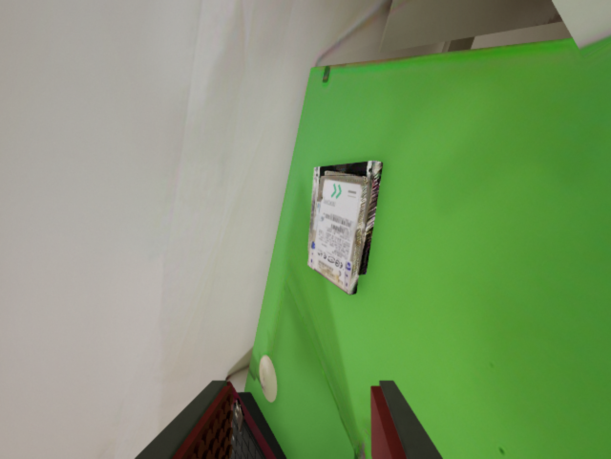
(1) In this picture, how far from the camera is the silver hard drive @ 329,257? Round it.
Solution: 24 centimetres
(2) For this image, determine the depth of point 211,420. Round it.
Solution: 7 centimetres
(3) If you measured from the camera, would point 237,401 or point 182,436 be closer?
Solution: point 182,436
(4) Which of point 361,249 and point 406,405 is the camera farther from?
Solution: point 361,249
(5) How much distance lies between the silver hard drive @ 329,257 and point 361,249, point to point? Round it.
Solution: 4 centimetres
